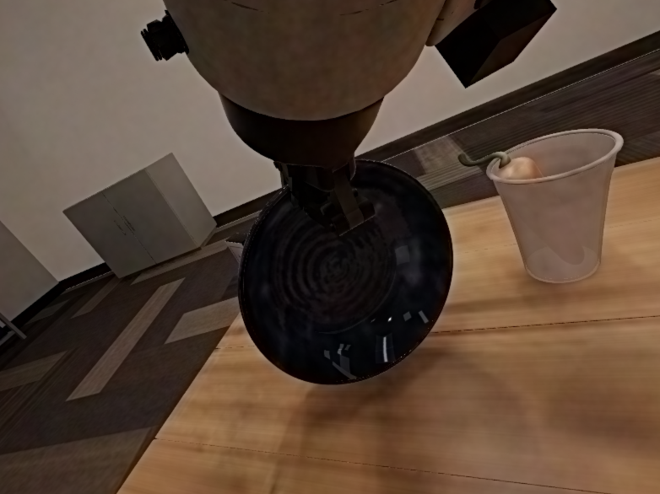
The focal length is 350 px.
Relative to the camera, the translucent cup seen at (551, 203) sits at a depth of 33.2cm.
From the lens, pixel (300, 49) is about 8.6cm away.
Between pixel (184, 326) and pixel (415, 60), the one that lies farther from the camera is pixel (184, 326).
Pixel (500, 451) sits 26.4cm from the camera.
